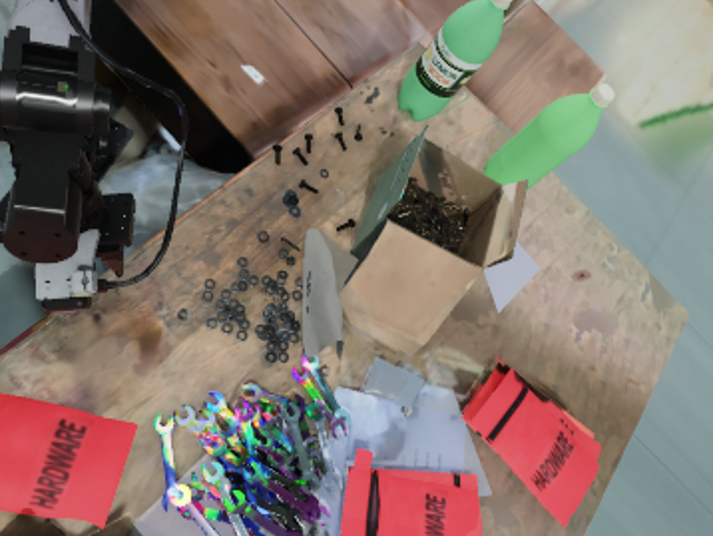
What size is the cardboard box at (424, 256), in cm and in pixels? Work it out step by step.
True span ≈ 30.2 cm
Opposite edges: (380, 340), (473, 167)
Apparent span = √((473 − 380)² + (340 − 167)²) = 196 px
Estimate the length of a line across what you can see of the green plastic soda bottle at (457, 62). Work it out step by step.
True span ≈ 8.5 cm
Opposite edges: (432, 40), (472, 75)
Apparent span = √((472 − 432)² + (75 − 40)²) = 53 px
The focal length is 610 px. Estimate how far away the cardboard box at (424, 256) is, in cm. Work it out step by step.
Depth = focal length × true span / apparent span = 610 × 30.2 / 196 = 94.0 cm
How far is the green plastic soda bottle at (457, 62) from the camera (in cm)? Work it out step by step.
Depth = focal length × true span / apparent span = 610 × 8.5 / 53 = 97.8 cm
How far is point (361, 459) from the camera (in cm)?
80.9
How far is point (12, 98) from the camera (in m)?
0.486
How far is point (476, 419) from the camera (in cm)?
87.7
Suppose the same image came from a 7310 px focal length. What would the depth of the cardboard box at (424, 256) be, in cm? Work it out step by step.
Depth = focal length × true span / apparent span = 7310 × 30.2 / 196 = 1126.3 cm
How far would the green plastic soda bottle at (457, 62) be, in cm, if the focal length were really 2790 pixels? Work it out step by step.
Depth = focal length × true span / apparent span = 2790 × 8.5 / 53 = 447.5 cm
